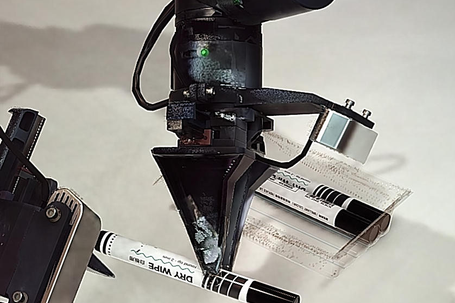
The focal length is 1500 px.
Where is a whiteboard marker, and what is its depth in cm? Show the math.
Pixel: (127, 249)
Edges: (170, 276), (178, 254)
Size in the image = sqrt((178 - 170)**2 + (276 - 254)**2) = 23 px
Physical size ~ 1.5 cm
Distance = focal length * physical size / size in the image = 1500 * 1.5 / 23 = 97.8 cm
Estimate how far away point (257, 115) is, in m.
0.955
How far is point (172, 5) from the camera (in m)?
1.001
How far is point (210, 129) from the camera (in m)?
0.942
